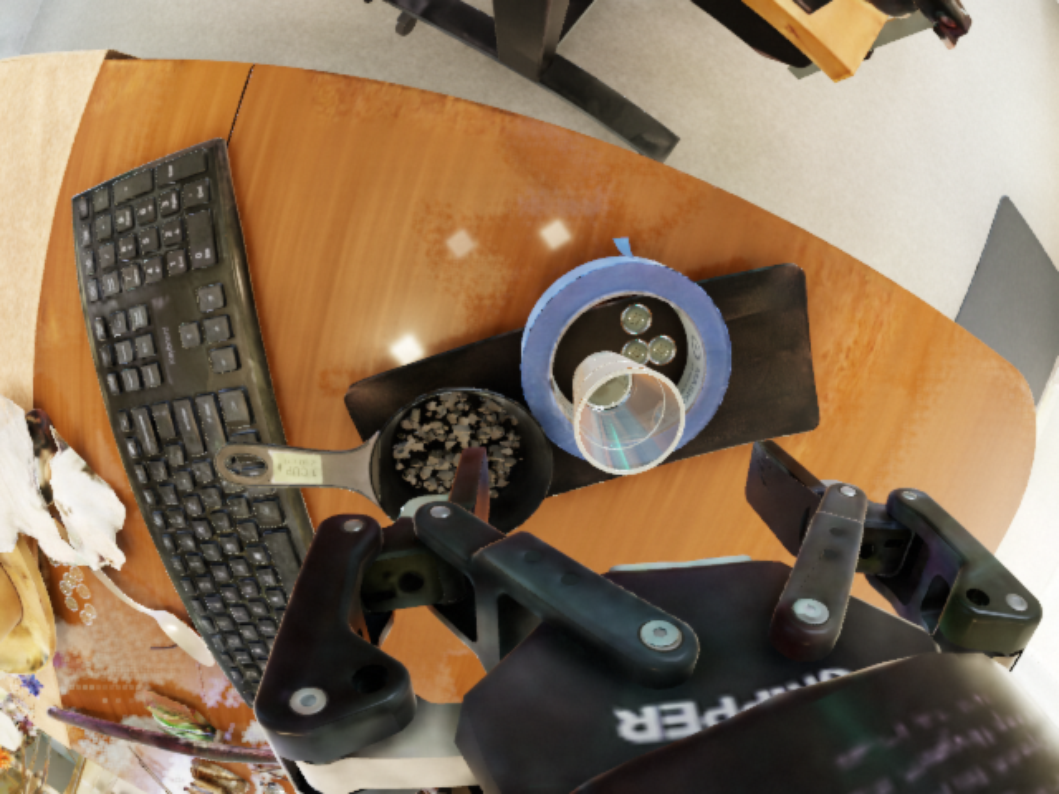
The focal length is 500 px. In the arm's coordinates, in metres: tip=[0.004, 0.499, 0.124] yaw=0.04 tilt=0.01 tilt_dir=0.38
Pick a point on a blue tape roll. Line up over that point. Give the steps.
Blue tape roll: at (566, 306)
Going straight down, the gripper lands at: (584, 388)
Error right in the image: about -0.009 m
Error up in the image: about 0.040 m
Image right, in the arm's axes = (cos(yaw), sin(yaw)) = (cos(0.04), sin(0.04)) = (0.999, 0.040)
Image up, in the arm's axes = (-sin(yaw), cos(yaw)) = (-0.040, 0.999)
Move = error right * image right + error up * image up = -0.009 * (0.999, 0.040) + 0.040 * (-0.040, 0.999) = (-0.011, 0.040) m
Goal = tip + move = (0.004, 0.499) + (-0.011, 0.040) = (-0.007, 0.539) m
Length of the move = sqrt((-0.011)^2 + 0.040^2) = 0.041 m
Lined up before moving (within 0.02 m)? 0.041 >= 0.02, so no
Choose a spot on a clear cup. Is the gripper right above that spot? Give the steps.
Clear cup: at (614, 397)
Going straight down, the gripper lands at: (584, 388)
Error right in the image: about 0.021 m
Error up in the image: about -0.014 m
Image right, in the arm's axes = (cos(yaw), sin(yaw)) = (cos(0.04), sin(0.04)) = (0.999, 0.040)
Image up, in the arm's axes = (-sin(yaw), cos(yaw)) = (-0.040, 0.999)
Move = error right * image right + error up * image up = 0.021 * (0.999, 0.040) + (-0.014) * (-0.040, 0.999) = (0.022, -0.013) m
Goal = tip + move = (0.004, 0.499) + (0.022, -0.013) = (0.026, 0.486) m
Length of the move = sqrt(0.022^2 + (-0.013)^2) = 0.026 m
Lined up (within 0.02 m)? 0.026 >= 0.02, so no
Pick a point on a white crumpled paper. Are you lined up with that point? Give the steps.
White crumpled paper: at (80, 511)
Going straight down, the gripper lands at: (584, 388)
Error right in the image: about -0.378 m
Error up in the image: about -0.097 m
Image right, in the arm's axes = (cos(yaw), sin(yaw)) = (cos(0.04), sin(0.04)) = (0.999, 0.040)
Image up, in the arm's axes = (-sin(yaw), cos(yaw)) = (-0.040, 0.999)
Move = error right * image right + error up * image up = -0.378 * (0.999, 0.040) + (-0.097) * (-0.040, 0.999) = (-0.374, -0.112) m
Goal = tip + move = (0.004, 0.499) + (-0.374, -0.112) = (-0.370, 0.387) m
Length of the move = sqrt((-0.374)^2 + (-0.112)^2) = 0.390 m
Lined up (within 0.02 m)? 0.390 >= 0.02, so no
